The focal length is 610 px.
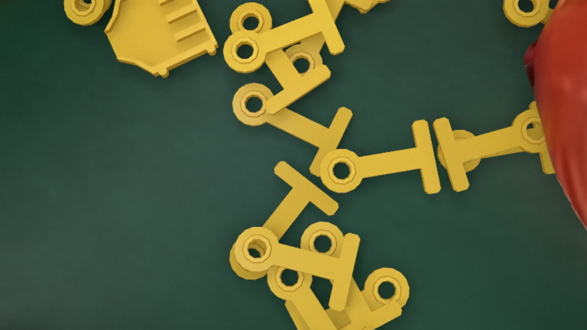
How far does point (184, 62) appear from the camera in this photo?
287 mm

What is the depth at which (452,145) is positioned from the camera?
276 millimetres

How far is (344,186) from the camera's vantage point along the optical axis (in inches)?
10.84

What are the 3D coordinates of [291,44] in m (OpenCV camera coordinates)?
(-0.001, -0.056, 0.283)

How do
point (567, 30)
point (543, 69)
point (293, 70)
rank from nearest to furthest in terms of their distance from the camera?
point (567, 30), point (543, 69), point (293, 70)

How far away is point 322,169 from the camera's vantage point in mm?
276

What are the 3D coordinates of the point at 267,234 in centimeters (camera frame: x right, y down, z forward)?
(-1.1, 3.1, 27.2)

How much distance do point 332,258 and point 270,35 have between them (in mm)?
106

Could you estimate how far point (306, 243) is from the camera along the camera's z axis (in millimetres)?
275

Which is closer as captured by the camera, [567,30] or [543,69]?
[567,30]

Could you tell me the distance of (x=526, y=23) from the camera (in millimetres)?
280

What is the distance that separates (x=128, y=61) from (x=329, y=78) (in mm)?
94

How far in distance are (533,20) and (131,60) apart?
18.8cm

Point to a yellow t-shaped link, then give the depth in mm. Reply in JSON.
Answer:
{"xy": [334, 136], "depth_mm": 281}

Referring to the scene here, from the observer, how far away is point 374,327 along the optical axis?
0.267m

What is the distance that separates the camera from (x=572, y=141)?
235 mm

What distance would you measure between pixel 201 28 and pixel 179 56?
0.017 meters

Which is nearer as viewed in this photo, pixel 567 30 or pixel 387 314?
pixel 567 30
